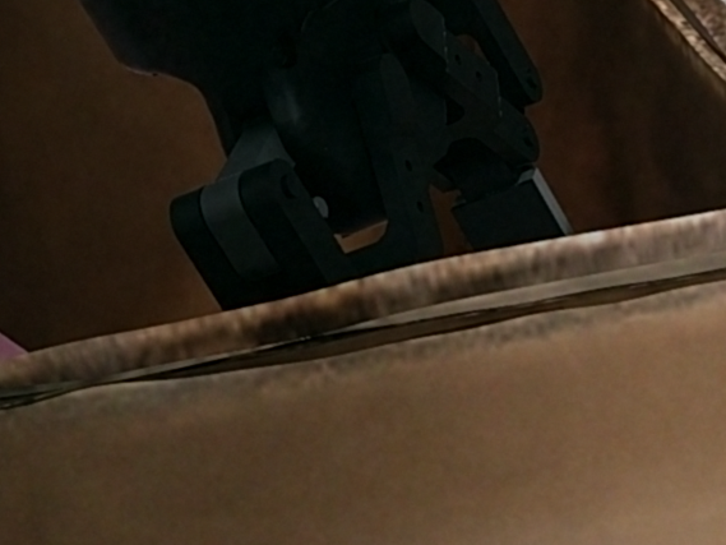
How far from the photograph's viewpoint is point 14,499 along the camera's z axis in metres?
0.54

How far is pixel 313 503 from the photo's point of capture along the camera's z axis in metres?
0.56

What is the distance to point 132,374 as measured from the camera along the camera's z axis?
0.55m

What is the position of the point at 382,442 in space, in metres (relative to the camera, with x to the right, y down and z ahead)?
(0.004, 0.032, 0.565)

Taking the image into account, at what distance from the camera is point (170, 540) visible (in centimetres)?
55.4

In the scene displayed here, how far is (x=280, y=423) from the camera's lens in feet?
1.83

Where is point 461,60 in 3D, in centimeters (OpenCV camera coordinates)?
(2.2, -4.7, 65.7)

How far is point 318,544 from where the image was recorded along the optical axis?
56.4 centimetres

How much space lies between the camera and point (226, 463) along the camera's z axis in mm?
555

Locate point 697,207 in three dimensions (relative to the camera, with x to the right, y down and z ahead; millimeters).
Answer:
(75, -15, 664)

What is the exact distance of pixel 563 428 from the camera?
0.58 m

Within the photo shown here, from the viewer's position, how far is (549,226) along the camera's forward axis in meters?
0.69

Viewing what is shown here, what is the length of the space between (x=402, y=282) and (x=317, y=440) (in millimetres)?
35
